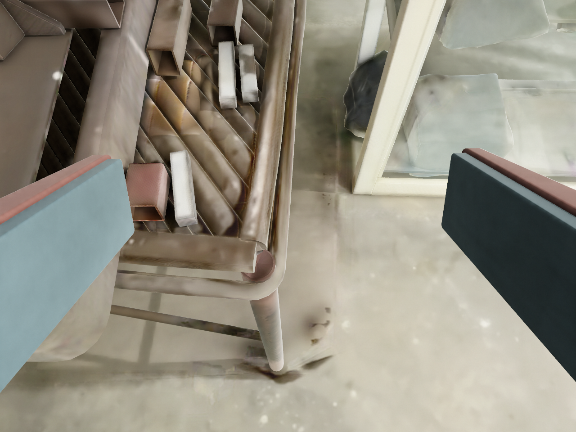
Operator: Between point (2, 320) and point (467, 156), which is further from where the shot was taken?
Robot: Between point (467, 156) and point (2, 320), the one lying at greater depth is point (467, 156).
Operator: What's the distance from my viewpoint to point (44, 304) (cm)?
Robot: The camera sees point (44, 304) at a depth of 6.4 centimeters.
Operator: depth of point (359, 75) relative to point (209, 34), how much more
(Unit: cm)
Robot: From the viewpoint, point (359, 75) is farther than point (209, 34) by approximately 57.3 centimeters.
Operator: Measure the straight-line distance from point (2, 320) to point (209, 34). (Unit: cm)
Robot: In the real scene, point (2, 320) and point (209, 34) are separated by 37.0 centimeters, point to point.
